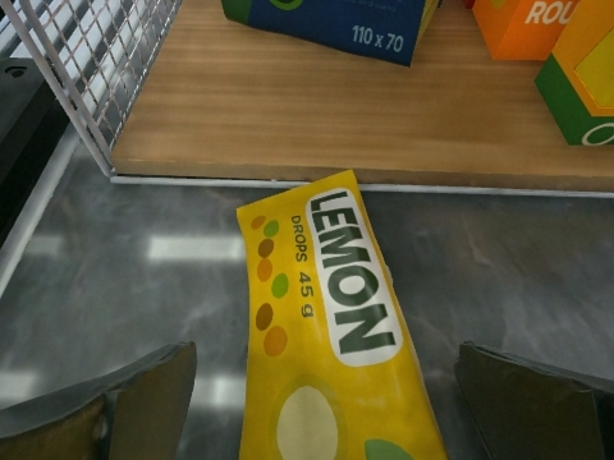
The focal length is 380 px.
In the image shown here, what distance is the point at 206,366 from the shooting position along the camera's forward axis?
0.431 feet

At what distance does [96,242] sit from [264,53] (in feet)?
0.441

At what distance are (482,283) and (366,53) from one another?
13.4 centimetres

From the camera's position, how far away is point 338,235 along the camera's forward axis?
12.5 centimetres

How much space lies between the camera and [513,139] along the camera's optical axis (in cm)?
17.5

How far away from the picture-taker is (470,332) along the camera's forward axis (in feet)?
0.456

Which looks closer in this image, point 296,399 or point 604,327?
point 296,399

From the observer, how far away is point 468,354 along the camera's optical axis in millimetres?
109

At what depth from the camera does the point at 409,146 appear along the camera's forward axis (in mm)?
172

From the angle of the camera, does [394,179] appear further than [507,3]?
No

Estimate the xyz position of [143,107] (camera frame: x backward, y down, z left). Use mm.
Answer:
(-186, -61, 81)

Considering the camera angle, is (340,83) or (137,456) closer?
(137,456)

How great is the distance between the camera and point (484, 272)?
0.152 meters

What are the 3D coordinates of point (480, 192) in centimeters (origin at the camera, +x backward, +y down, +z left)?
(-17.1, -1.7, -7.8)

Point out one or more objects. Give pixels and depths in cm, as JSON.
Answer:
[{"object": "white wire shelf rack", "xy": [200, 97], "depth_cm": 19.0}, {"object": "yellow packet", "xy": [354, 334], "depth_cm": 10.7}]

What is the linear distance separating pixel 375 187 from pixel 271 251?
6.5cm

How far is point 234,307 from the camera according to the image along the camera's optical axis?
143 millimetres

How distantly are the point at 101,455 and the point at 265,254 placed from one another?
7.9 centimetres
